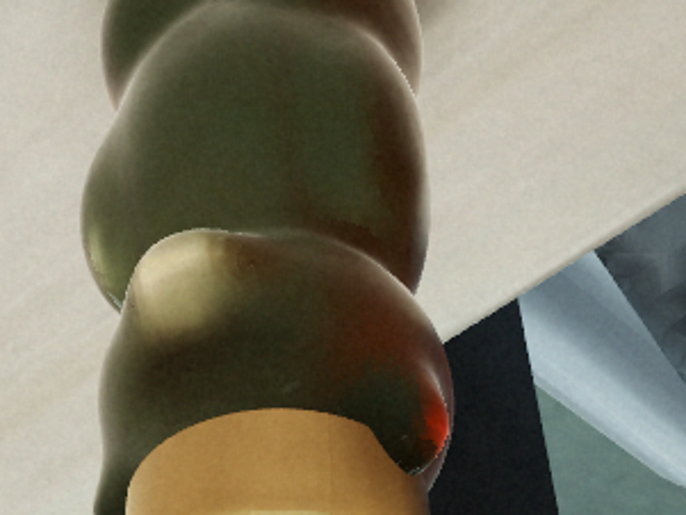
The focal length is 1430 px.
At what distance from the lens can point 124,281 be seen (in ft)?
0.733

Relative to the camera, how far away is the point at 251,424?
181mm

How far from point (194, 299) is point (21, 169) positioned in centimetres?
13.1

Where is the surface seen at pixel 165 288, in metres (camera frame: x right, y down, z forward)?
(-0.024, 0.004, 0.190)

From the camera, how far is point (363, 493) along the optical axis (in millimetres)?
177

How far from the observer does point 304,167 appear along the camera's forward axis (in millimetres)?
214

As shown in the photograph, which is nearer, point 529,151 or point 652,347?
point 529,151

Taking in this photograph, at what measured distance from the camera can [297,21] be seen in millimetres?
236

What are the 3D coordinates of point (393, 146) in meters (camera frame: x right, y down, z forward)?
(0.007, -0.017, 0.217)

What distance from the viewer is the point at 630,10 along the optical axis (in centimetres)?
28.8

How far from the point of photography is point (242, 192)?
21.1 centimetres

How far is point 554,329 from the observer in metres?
0.842

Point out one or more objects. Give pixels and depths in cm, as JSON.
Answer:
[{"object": "honey bottle", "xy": [199, 194], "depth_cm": 21.3}]

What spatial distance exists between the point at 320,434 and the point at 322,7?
0.293ft

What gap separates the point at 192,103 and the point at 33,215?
108mm

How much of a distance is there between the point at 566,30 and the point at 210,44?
90 millimetres
